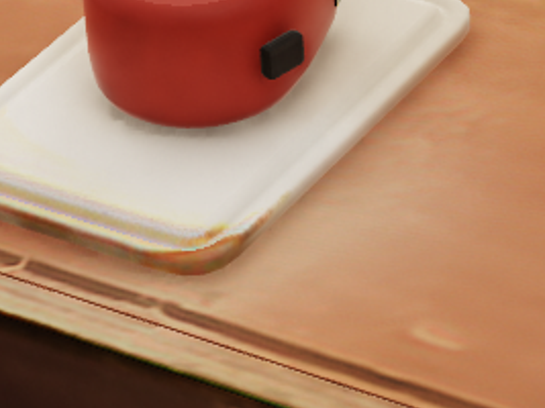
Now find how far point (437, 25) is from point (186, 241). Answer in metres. 0.15m
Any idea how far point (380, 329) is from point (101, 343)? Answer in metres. 0.08m
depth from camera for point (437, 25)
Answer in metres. 1.29m
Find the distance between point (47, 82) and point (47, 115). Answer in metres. 0.02m
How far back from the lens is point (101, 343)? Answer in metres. 1.16m
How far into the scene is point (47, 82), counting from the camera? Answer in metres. 1.27m
